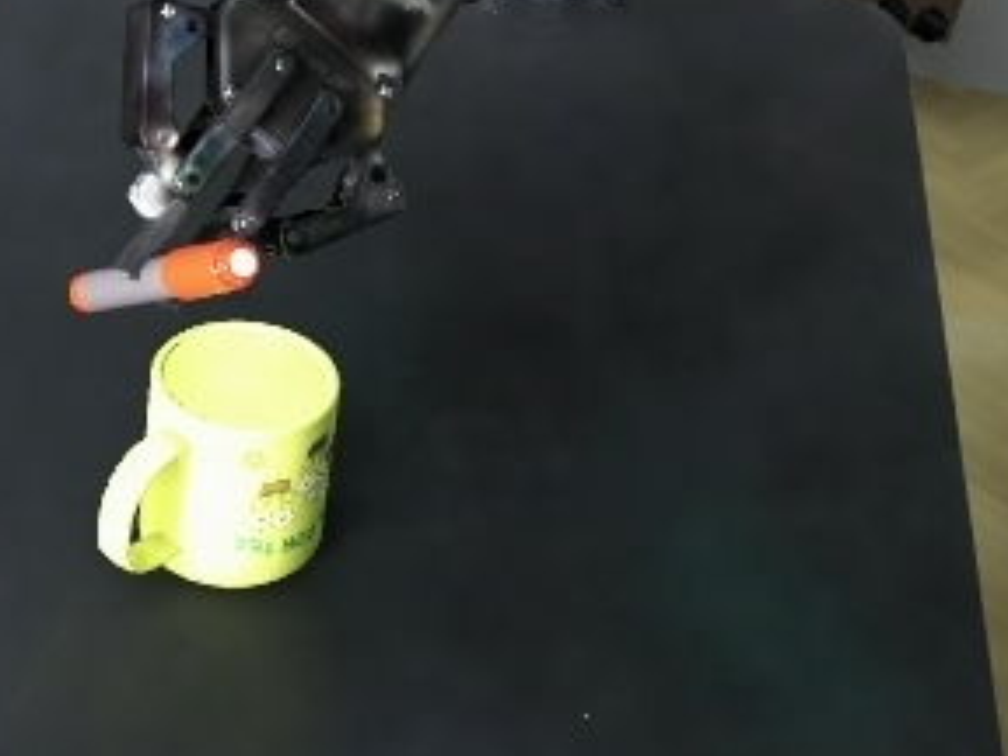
grip width for the lime green mug: 8.5cm
the lime green mug longest dimension: 12.3cm
